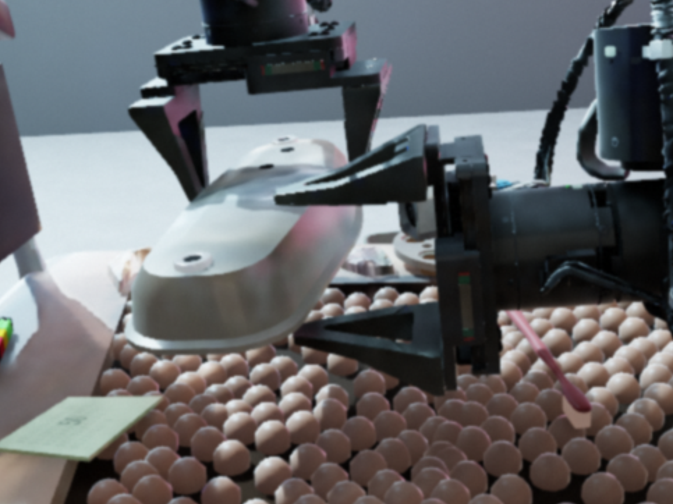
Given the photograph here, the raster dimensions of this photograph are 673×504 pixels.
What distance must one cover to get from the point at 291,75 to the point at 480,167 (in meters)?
0.13

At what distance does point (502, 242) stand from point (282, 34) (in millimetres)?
168

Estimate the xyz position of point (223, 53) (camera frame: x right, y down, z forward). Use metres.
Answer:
(-0.059, -0.104, 0.490)

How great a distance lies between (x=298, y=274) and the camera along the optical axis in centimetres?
42.9

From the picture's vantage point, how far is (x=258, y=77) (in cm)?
49.0

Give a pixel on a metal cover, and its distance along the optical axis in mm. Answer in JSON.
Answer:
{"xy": [245, 279], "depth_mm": 400}

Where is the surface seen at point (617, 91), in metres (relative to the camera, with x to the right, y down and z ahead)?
(0.122, -0.070, 0.407)

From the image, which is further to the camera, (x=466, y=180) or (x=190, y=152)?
(x=190, y=152)

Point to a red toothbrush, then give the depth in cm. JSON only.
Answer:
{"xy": [577, 412], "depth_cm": 49.3}

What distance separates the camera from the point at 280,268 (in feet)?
1.36

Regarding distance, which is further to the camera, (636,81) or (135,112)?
(135,112)

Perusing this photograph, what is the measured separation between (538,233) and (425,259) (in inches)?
11.59

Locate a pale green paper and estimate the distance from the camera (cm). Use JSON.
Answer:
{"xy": [95, 419], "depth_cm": 52.3}

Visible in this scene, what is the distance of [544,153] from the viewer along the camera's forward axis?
1.772 ft

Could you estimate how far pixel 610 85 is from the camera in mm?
409

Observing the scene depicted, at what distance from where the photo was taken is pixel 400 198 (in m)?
0.41

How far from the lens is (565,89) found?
0.51 meters

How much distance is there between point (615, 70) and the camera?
1.331 feet

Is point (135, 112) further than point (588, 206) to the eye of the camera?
Yes

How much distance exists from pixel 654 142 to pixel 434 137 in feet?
0.32
